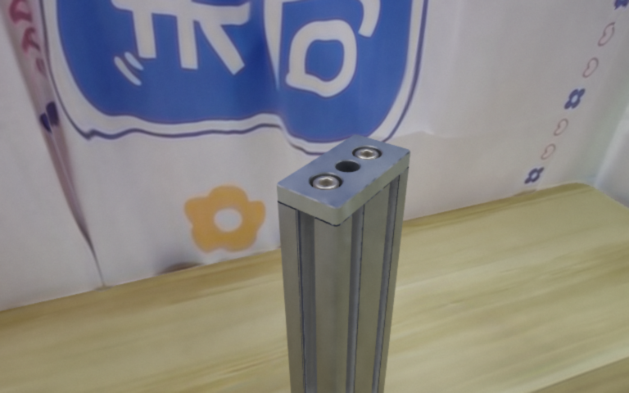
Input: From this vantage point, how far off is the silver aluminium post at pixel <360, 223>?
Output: Its depth is about 17.6 centimetres.
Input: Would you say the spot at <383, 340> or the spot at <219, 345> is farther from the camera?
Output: The spot at <219, 345>.
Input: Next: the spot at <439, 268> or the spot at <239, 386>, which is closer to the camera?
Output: Going with the spot at <239, 386>.
